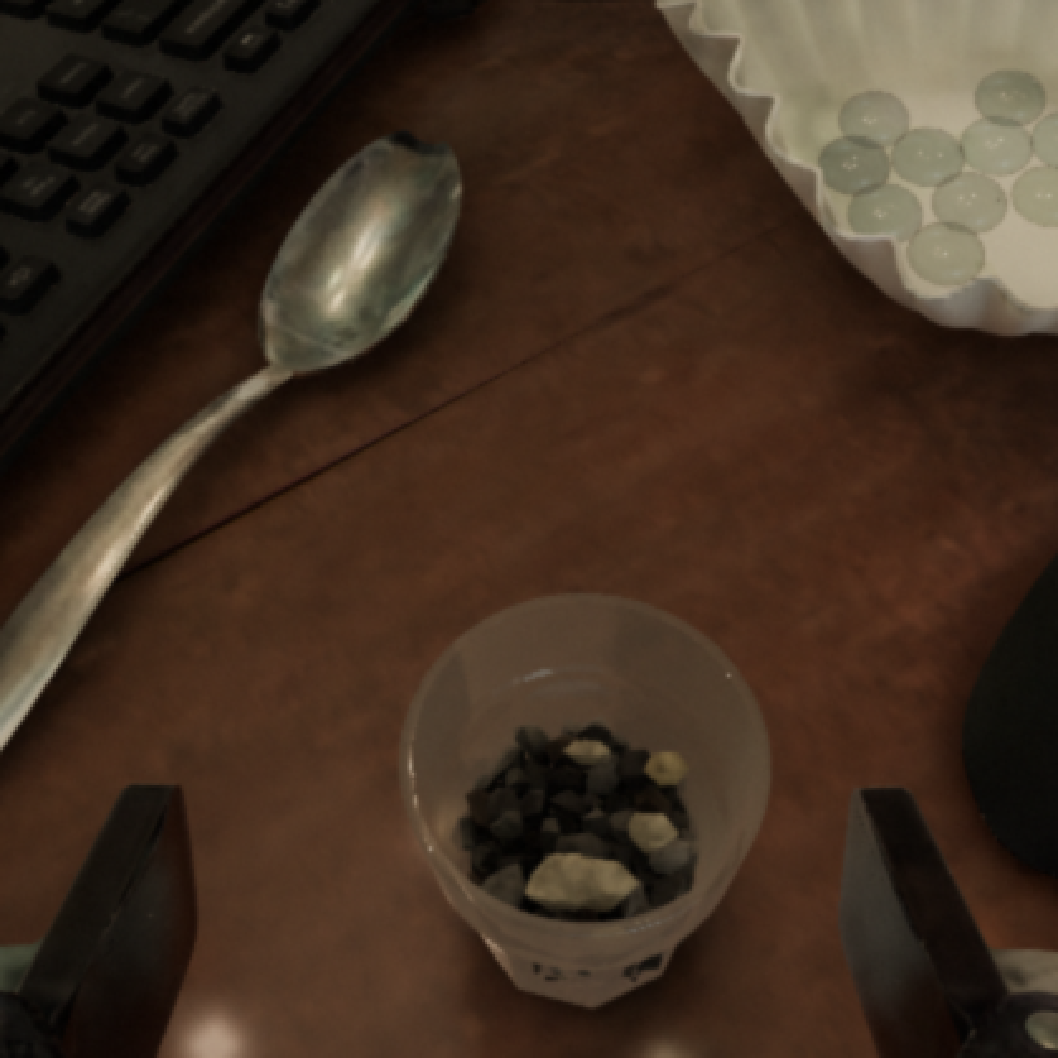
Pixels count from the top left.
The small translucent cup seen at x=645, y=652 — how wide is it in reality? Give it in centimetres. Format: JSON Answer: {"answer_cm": 5.3}
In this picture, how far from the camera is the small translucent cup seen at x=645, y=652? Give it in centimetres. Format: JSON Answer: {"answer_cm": 21.5}
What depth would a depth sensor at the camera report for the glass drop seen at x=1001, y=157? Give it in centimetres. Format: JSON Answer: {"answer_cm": 33.7}
